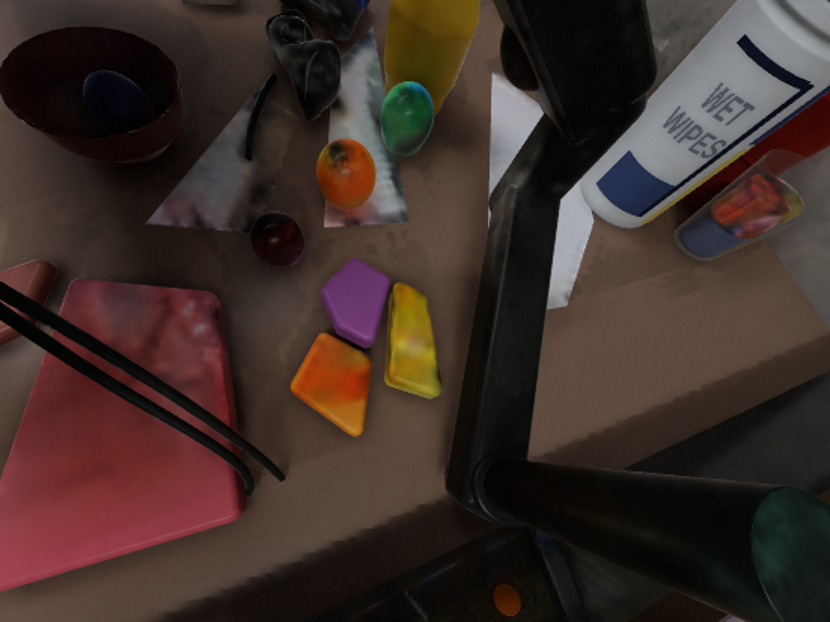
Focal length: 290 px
[request] Would you mind estimating how wide the clear cup seen at <716, 223> is?
[reply] 2.9 inches
[request] Would you mind estimating how wide the yellow block seen at <408, 320> is?
[reply] 1.5 inches
[request] Would you mind estimating how wide the purple pentagonal block seen at <354, 307> is?
[reply] 2.2 inches
[request] Would you mind estimating how wide the orange block seen at <342, 399> is?
[reply] 2.3 inches
[request] Whats the length of the yellow block seen at <408, 320>
[reply] 3.7 inches
